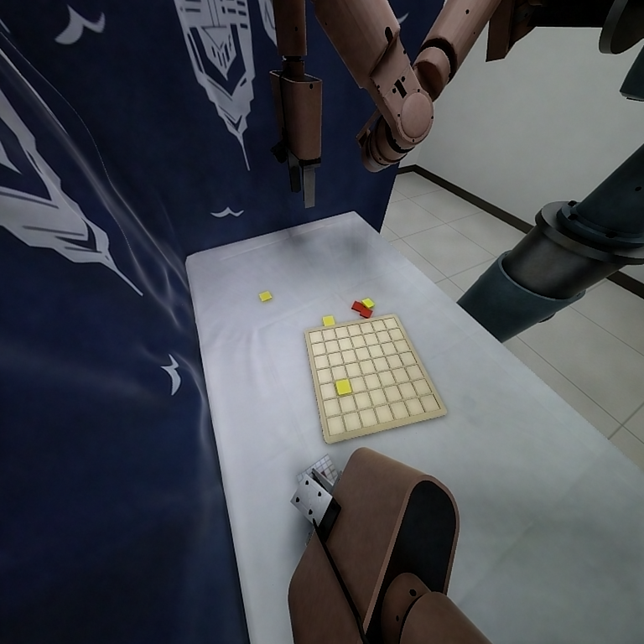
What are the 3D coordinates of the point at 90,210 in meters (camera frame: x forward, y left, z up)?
(0.217, 0.261, 0.126)

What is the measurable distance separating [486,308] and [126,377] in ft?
2.39

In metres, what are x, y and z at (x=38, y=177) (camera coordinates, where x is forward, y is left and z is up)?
(0.169, 0.249, 0.127)

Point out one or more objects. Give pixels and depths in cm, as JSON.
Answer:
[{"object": "beige grid board", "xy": [354, 350], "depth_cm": 40.8}]

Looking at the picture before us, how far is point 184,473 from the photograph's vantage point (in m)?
0.22

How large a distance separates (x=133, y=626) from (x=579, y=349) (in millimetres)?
2103

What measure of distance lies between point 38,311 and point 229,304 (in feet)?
1.04

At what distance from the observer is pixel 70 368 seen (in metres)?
0.16

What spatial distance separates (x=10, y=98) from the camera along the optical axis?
0.538ft

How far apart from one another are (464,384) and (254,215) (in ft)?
2.31

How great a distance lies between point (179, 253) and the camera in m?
0.54

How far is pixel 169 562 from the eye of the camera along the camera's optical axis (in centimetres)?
15.6

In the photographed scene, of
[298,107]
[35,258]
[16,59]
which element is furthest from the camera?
[298,107]

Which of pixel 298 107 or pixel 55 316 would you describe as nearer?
pixel 55 316

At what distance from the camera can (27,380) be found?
12.4 centimetres

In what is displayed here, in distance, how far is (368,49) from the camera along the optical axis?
9.66 inches

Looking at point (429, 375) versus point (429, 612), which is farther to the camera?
point (429, 375)

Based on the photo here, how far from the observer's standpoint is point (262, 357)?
1.326ft
